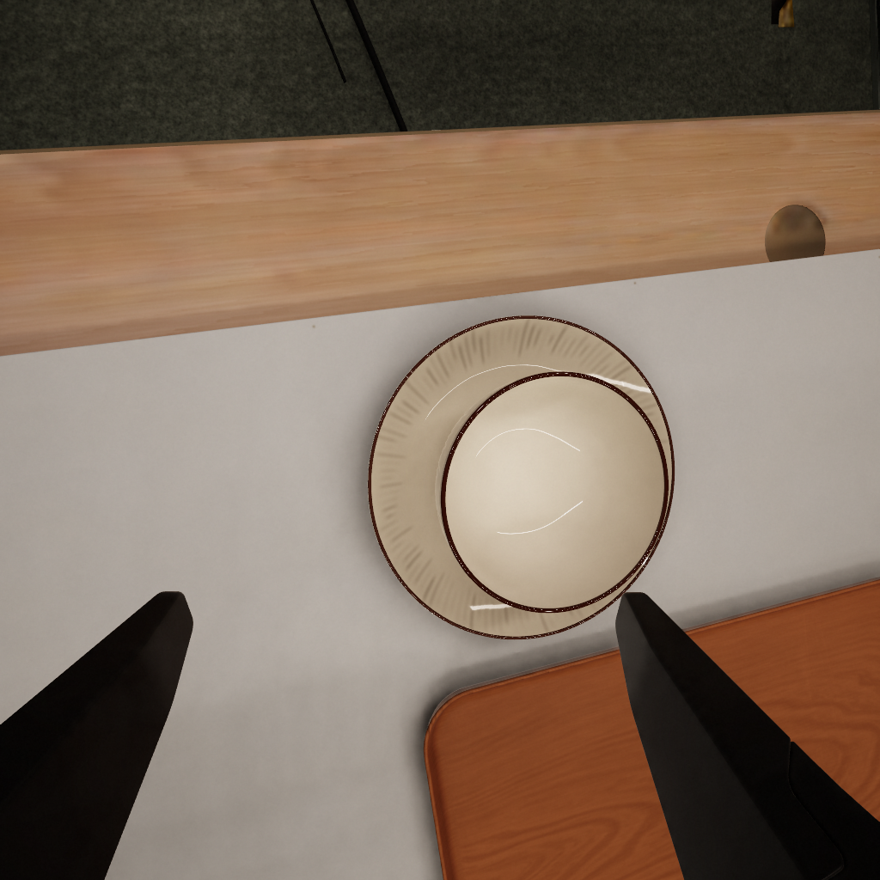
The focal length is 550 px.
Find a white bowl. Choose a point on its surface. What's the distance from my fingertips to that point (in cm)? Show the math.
Where the fingertips would meet: at (403, 609), depth ≈ 11.0 cm
White bowl: at (510, 520), depth ≈ 31.7 cm
Forward = object depth - fingertip depth = 31.7 - 11.0 = 20.7 cm
Right of the fingertips ≈ 4.8 cm
Down from the fingertips ≈ 1.2 cm
Distance = √(forward² + right² + down²) = √(20.7² + 4.8² + 1.2²) = 21.3 cm
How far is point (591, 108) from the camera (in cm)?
101.2
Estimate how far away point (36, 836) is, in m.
0.07
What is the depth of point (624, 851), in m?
0.36
